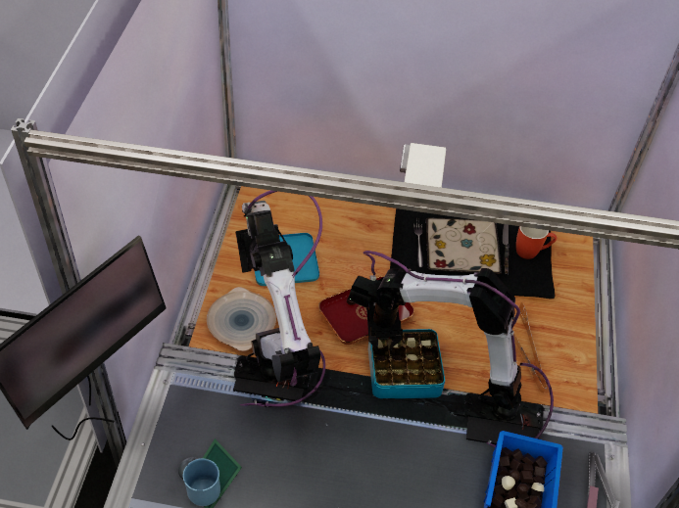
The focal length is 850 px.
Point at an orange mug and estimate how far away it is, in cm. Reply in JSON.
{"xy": [530, 243], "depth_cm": 246.9}
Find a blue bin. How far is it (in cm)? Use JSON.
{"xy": [553, 473], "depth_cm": 201.5}
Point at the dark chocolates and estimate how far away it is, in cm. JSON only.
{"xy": [533, 505], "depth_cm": 196.2}
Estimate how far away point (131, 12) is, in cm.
191.8
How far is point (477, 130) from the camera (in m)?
2.51
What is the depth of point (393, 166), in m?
2.67
